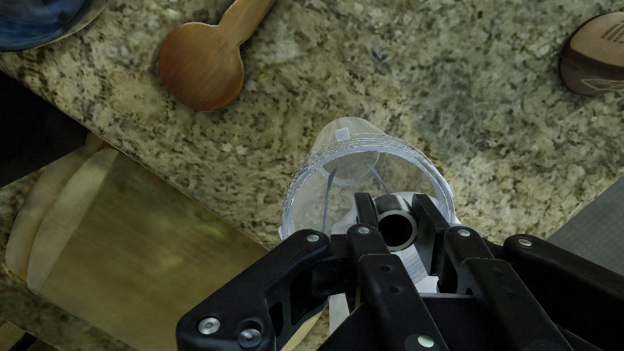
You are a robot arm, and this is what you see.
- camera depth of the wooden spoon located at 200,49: 31.1 cm.
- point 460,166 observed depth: 35.3 cm.
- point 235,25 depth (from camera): 29.8 cm.
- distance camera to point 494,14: 30.4 cm.
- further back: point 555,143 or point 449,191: Point 555,143.
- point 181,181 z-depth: 36.8 cm.
